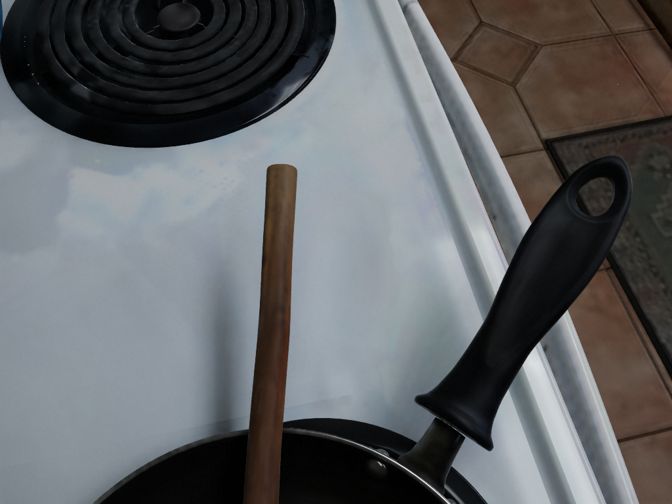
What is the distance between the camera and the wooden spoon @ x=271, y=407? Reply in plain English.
It's 256 mm away.
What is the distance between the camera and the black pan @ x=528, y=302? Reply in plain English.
It's 259 mm away.
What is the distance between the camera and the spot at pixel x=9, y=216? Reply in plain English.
It's 378 mm away.
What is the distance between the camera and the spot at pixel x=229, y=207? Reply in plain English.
It's 382 mm away.
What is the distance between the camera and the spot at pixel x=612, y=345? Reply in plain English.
It's 1291 mm away.
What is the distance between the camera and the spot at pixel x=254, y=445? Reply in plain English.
It's 252 mm away.
